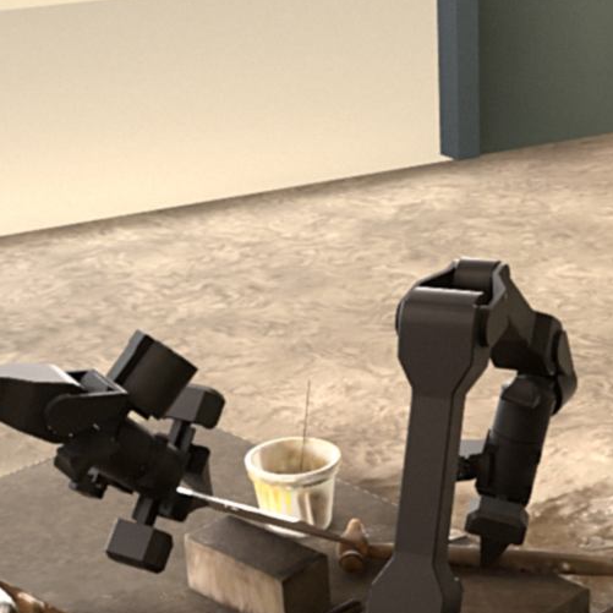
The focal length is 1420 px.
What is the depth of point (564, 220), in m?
2.954
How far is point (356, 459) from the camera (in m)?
1.925
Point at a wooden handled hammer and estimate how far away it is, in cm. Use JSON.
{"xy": [551, 559], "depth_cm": 152.6}
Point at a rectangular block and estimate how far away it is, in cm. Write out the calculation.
Position in the image: (235, 547)
Opposite edges: (186, 535), (330, 607)
Size in the image = sqrt((330 - 186)^2 + (607 - 535)^2) = 161 px
Real size: about 17.3 cm
Distance = focal length * real size / size in the image = 1420 * 17.3 / 161 = 152.6 cm
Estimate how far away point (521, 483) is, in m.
1.482
